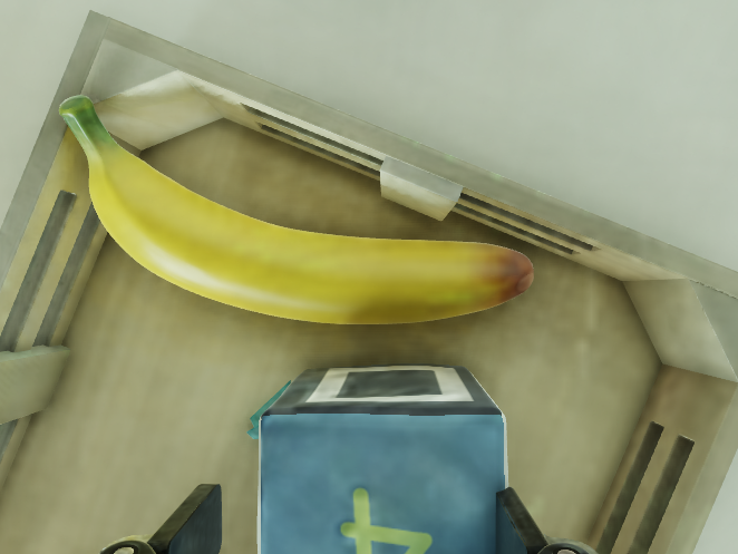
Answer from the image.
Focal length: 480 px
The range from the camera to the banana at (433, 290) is 18 cm.
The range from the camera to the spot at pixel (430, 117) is 23 cm.
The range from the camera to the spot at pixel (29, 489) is 23 cm.
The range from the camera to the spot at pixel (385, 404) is 15 cm.
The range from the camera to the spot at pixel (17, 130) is 24 cm.
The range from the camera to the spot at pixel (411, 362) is 22 cm.
